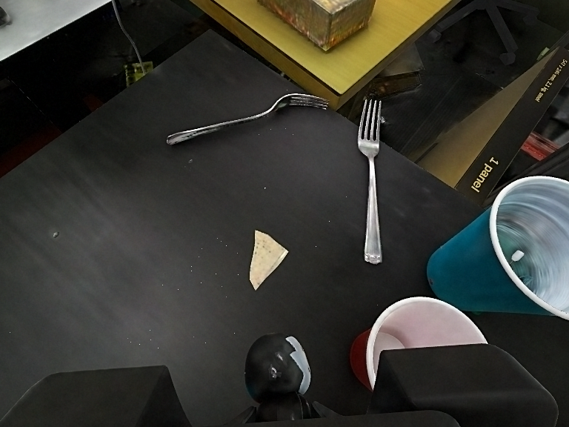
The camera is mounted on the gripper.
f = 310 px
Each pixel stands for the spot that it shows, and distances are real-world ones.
Distance of the spot at pixel (20,389) relative to the spot at pixel (521,315)? A rough figure will do. Approx. 44 cm.
Estimate how far from the lens the dark toy at (281,381) is. A rough figure will do. Approx. 13 cm.
Quick one: depth of the silver fork at (370,247)? A rough figure will do. Approx. 30 cm.
Depth comparison between the spot at pixel (347,363) and the spot at pixel (430,321): which is farther? The spot at pixel (347,363).
What is the Euclidean distance between the dark toy at (281,381) and the silver fork at (370,247)? A rough figure will do. Approx. 20 cm.
Find the distance between the spot at pixel (20,389) and the camera. A rough figure will do. Approx. 24 cm.
What's the z-distance of the spot at pixel (394,343) from the camera? A rough figure will do. Approx. 24 cm.
